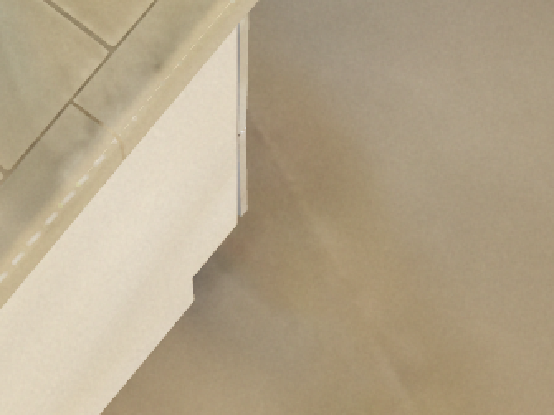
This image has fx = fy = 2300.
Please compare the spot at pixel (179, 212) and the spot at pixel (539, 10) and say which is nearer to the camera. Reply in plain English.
Of the spot at pixel (539, 10) and the spot at pixel (179, 212), the one nearer the lens is the spot at pixel (179, 212).

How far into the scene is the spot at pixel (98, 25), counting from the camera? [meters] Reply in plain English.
The distance between the lens and the spot at pixel (98, 25) is 1.57 m.

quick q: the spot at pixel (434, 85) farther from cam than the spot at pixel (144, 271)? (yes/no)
yes

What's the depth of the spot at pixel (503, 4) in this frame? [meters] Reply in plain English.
The distance from the camera to the spot at pixel (503, 4) comes out to 2.55 m.

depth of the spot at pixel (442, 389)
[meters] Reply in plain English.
The estimated depth of the spot at pixel (442, 389) from the camera is 2.44 m.

